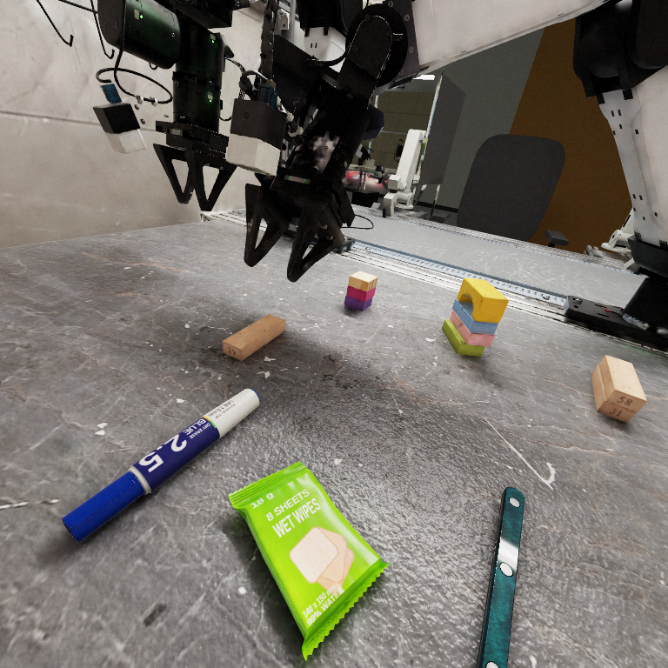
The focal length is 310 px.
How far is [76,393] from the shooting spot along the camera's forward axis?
0.251 m

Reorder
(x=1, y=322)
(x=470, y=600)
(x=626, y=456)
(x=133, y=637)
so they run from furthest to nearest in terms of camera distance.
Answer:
(x=1, y=322) > (x=626, y=456) > (x=470, y=600) > (x=133, y=637)

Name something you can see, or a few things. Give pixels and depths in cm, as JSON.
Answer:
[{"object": "natural wood block", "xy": [268, 330], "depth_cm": 33.6}, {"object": "yellow wood block", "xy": [484, 292], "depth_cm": 33.7}, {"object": "fork", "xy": [504, 604], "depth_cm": 15.3}]

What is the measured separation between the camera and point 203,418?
0.219m

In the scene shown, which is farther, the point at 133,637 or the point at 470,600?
the point at 470,600

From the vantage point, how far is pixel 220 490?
0.195m

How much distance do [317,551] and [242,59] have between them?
1.004m

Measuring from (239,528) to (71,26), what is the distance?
30.92 inches

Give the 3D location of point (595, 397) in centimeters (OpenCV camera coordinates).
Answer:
(27.1, 6.5, 32.2)

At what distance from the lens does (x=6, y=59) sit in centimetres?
46.2

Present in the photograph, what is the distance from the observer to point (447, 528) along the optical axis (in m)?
0.191

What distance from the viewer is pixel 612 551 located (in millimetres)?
191

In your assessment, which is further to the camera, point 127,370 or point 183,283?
point 183,283

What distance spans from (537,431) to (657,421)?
14.1 centimetres

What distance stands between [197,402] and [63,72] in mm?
648

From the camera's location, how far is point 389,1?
275 millimetres

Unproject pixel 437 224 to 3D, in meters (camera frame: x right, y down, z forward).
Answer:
(0.345, -0.365, 1.039)

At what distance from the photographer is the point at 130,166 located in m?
0.644
